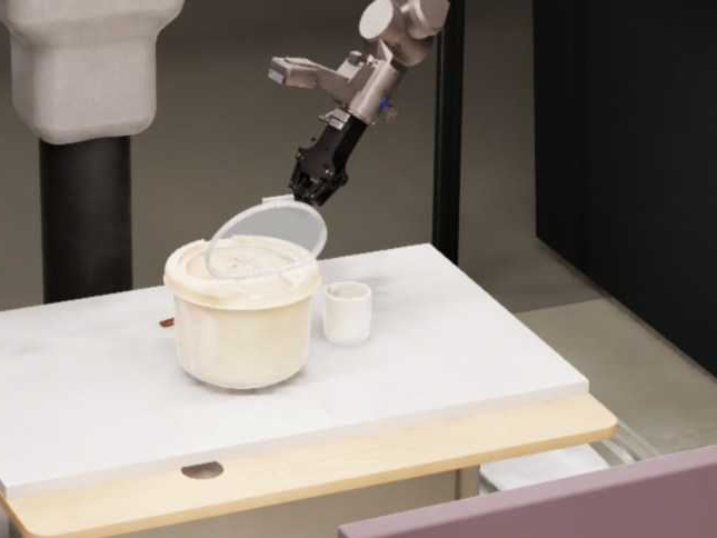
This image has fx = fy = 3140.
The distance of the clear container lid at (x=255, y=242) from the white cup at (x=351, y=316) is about 0.27 m.
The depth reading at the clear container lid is 3.97 m.
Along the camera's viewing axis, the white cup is 4.19 m out.
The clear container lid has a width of 0.20 m.
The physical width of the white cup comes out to 0.06 m.
